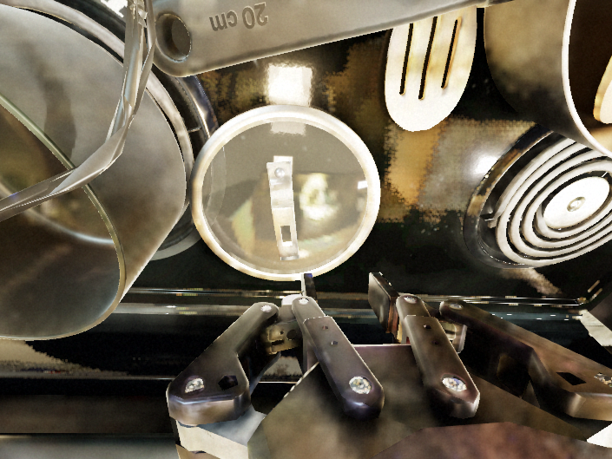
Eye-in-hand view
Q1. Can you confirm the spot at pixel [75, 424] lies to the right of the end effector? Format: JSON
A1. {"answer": false}

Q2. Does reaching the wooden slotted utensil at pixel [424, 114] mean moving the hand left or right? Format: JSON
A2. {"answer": "right"}

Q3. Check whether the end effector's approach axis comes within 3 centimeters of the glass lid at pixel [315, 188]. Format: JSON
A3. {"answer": false}

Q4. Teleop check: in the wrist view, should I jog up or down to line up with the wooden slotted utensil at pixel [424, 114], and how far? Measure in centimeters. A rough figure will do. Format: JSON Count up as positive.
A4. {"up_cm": 12}

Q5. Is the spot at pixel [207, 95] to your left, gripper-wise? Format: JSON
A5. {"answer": true}

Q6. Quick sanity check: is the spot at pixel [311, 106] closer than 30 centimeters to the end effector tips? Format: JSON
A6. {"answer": true}

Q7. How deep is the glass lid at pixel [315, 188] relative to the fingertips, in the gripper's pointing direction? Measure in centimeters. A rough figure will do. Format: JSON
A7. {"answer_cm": 6}

